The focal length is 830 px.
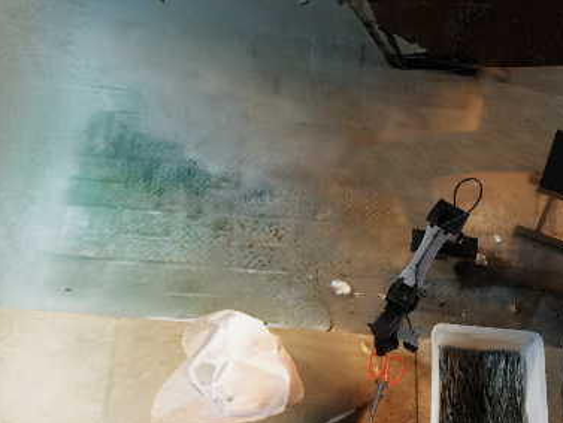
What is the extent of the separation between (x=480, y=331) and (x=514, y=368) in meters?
0.156

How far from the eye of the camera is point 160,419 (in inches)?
86.24

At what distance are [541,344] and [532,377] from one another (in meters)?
0.098

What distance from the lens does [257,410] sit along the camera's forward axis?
2153 mm

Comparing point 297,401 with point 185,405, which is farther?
point 297,401

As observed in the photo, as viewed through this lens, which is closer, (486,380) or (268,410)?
(268,410)

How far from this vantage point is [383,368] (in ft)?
7.993

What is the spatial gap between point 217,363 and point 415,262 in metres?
0.603

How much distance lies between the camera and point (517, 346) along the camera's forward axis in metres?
2.442

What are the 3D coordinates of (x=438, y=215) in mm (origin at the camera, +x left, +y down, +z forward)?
(-420, 13, 2244)

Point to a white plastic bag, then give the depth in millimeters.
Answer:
(209, 392), 2130 millimeters

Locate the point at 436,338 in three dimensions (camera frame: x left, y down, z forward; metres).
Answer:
(-0.446, 0.365, 2.386)

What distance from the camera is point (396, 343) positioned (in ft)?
7.796

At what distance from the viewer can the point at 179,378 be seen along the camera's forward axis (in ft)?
7.119

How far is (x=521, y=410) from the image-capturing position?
236.6 cm

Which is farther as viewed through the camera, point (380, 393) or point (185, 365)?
point (380, 393)

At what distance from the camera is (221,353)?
2219 millimetres

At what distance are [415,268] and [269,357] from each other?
46.5 cm
